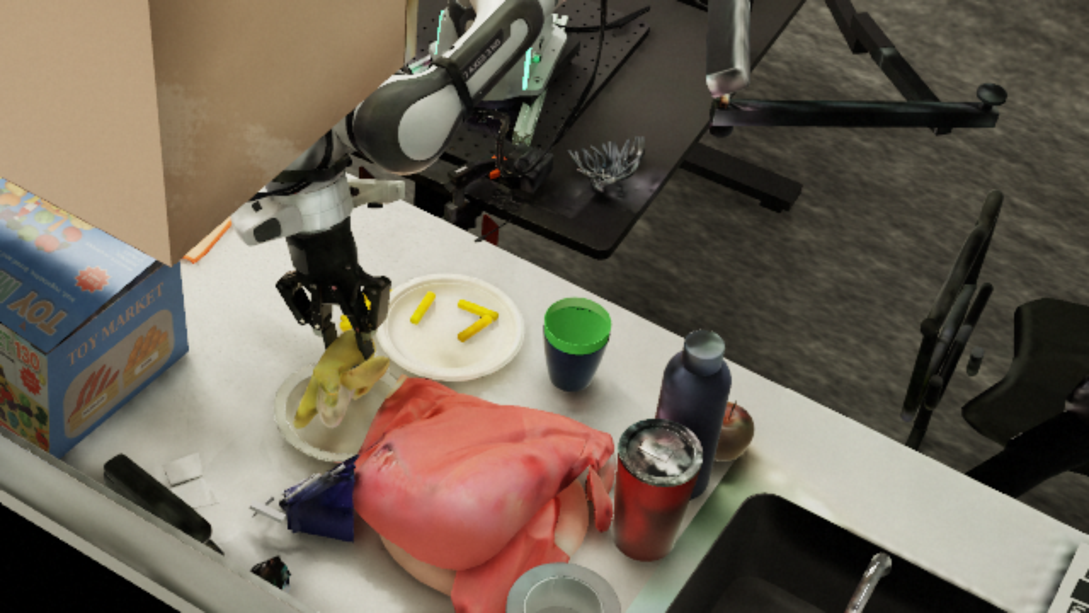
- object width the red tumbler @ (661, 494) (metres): 0.08
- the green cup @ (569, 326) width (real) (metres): 0.08
